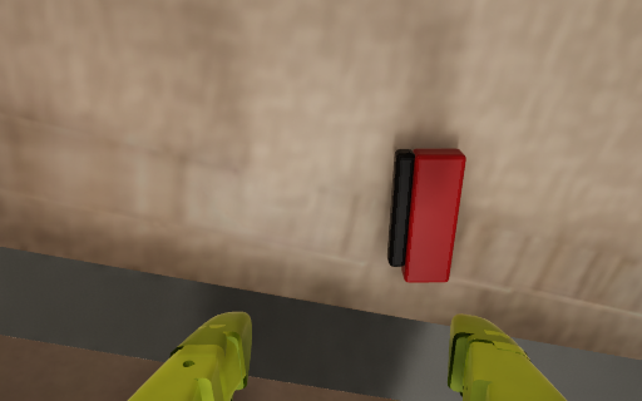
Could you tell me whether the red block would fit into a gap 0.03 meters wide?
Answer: yes
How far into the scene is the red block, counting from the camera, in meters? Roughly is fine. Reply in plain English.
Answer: The red block has a depth from the camera of 0.11 meters.
